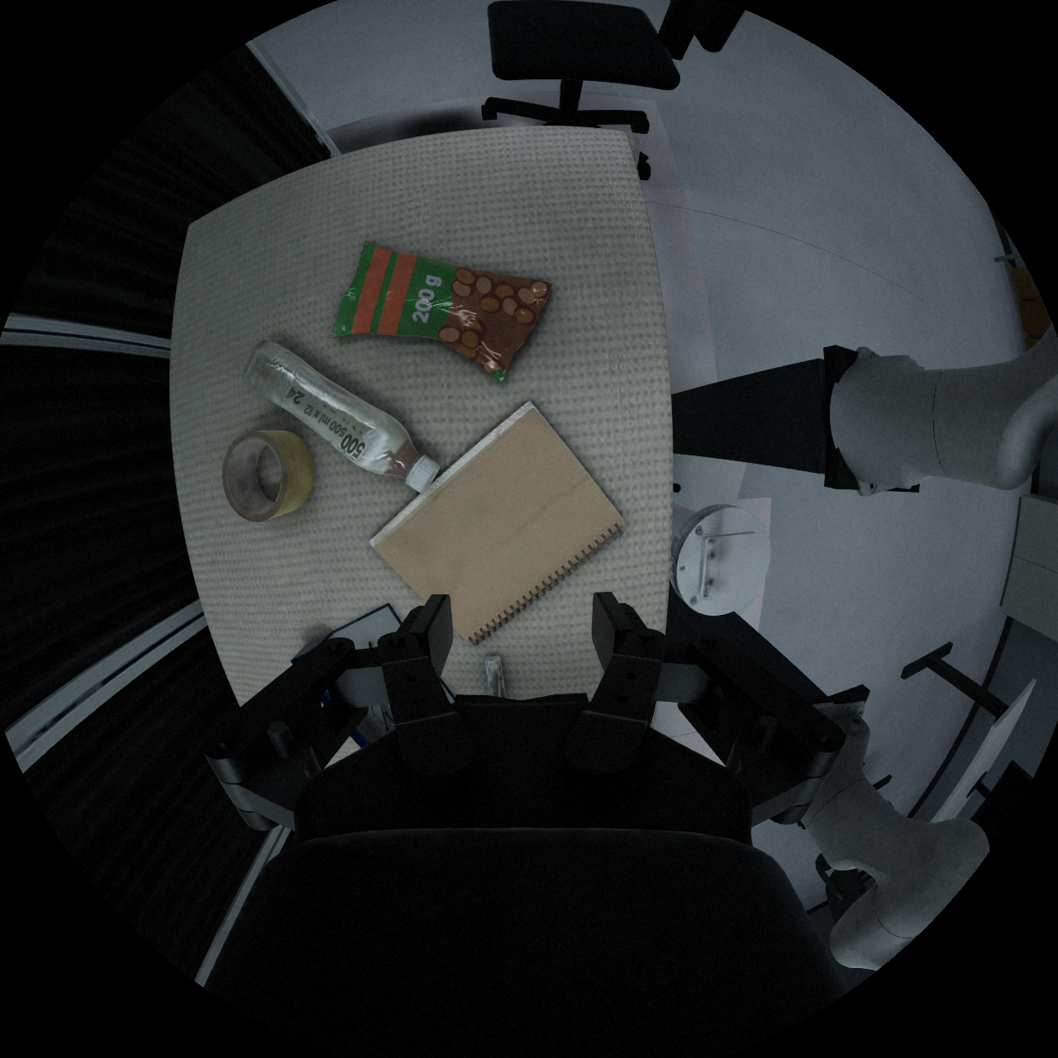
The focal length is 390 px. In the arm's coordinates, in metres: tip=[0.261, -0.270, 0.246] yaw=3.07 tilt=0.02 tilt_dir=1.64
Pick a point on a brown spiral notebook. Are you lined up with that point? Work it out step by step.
Brown spiral notebook: pixel (538, 498)
Where the gripper would land: (521, 515)
Error right in the image ≈ 0.016 m
Error up in the image ≈ 0.015 m
Image right, in the arm's axes = (cos(yaw), sin(yaw)) = (cos(3.07), sin(3.07)) = (-0.997, 0.072)
Image up, in the arm's axes = (-sin(yaw), cos(yaw)) = (-0.072, -0.997)
Move = error right * image right + error up * image up = 0.016 * (-0.997, 0.072) + 0.015 * (-0.072, -0.997) = (-0.017, -0.014) m
Target = tip + move = (0.261, -0.270) + (-0.017, -0.014) = (0.244, -0.284) m
Length of the move = sqrt((-0.017)^2 + (-0.014)^2) = 0.022 m
Lined up (within 0.02 m)? 0.022 >= 0.02, so no
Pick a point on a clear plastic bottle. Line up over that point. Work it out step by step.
Clear plastic bottle: pixel (356, 439)
Where the gripper would land: (521, 515)
Error right in the image ≈ -0.142 m
Error up in the image ≈ 0.076 m
Image right, in the arm's axes = (cos(yaw), sin(yaw)) = (cos(3.07), sin(3.07)) = (-0.997, 0.072)
Image up, in the arm's axes = (-sin(yaw), cos(yaw)) = (-0.072, -0.997)
Move = error right * image right + error up * image up = -0.142 * (-0.997, 0.072) + 0.076 * (-0.072, -0.997) = (0.136, -0.086) m
Target = tip + move = (0.261, -0.270) + (0.136, -0.086) = (0.397, -0.356) m
Length of the move = sqrt(0.136^2 + (-0.086)^2) = 0.161 m
Lined up before moving (within 0.02 m)? 0.161 >= 0.02, so no
